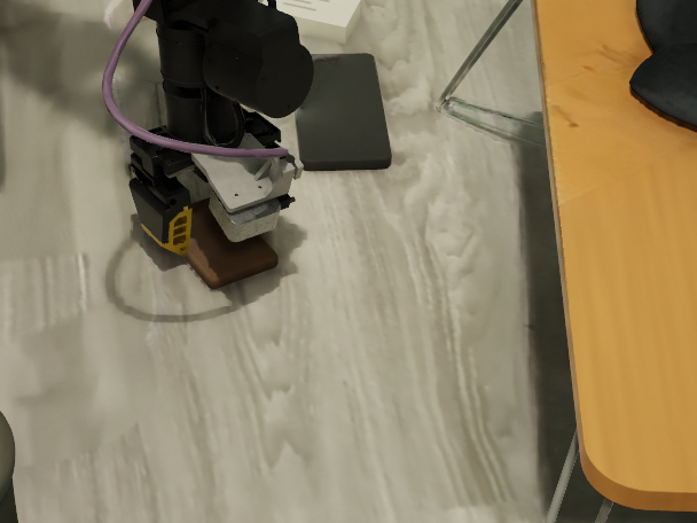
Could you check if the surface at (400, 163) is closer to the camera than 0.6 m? No
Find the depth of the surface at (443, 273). Looks like 1.36 m.
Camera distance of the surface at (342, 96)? It's roughly 1.52 m from the lens.
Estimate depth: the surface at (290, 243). The surface at (290, 243) sits about 1.39 m away.
